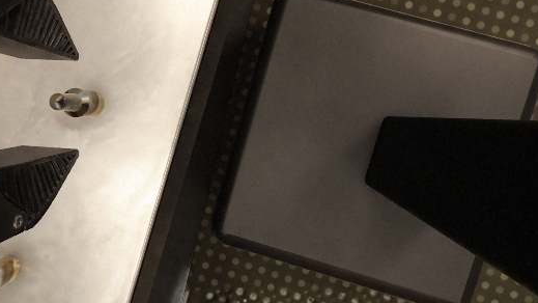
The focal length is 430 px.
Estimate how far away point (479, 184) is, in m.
0.46
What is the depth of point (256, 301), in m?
1.13
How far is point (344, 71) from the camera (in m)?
0.88
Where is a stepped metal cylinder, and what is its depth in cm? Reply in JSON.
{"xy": [62, 102], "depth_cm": 19.9}
